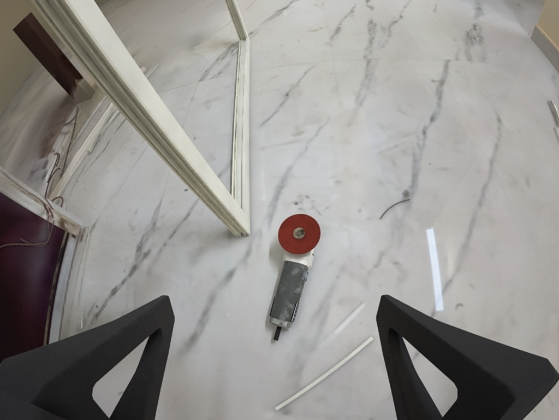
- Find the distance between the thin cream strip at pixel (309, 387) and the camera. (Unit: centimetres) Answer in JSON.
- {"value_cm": 56}
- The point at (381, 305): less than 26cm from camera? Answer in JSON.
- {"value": true}
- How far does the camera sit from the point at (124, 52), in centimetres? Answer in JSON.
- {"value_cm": 29}
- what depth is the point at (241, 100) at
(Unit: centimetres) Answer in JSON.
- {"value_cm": 98}
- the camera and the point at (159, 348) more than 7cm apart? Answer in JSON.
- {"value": true}
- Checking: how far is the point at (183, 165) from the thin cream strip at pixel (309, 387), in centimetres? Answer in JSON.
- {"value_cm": 55}
